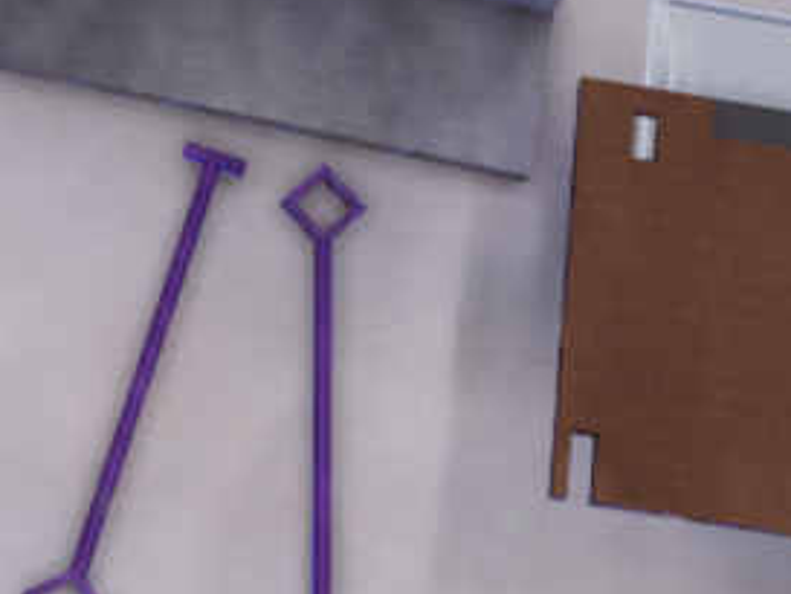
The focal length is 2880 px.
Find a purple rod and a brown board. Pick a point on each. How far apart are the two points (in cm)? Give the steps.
Purple rod: at (192, 230), depth ~ 132.7 cm
Brown board: at (705, 325), depth ~ 122.5 cm
Difference in the image plane ~ 21.5 cm
Depth difference = 132.7 - 122.5 = 10.2 cm
Distance = sqrt(difference in the image plane**2 + depth difference**2) = sqrt(21.5**2 + 10.2**2) = 23.8 cm
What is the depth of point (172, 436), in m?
1.305
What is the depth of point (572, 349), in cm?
121.6
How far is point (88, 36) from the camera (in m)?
1.349
